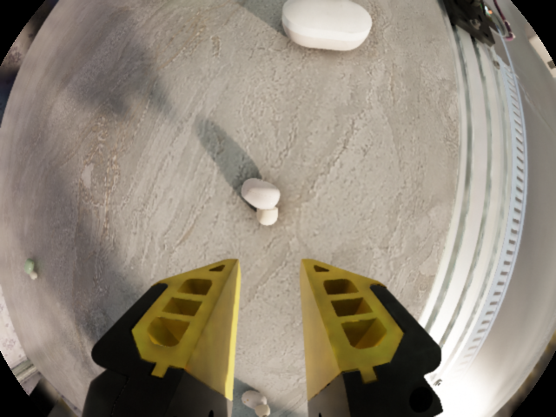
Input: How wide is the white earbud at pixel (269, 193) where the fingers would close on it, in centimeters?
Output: 1.6 cm
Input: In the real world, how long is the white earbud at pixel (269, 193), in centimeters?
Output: 2.5 cm
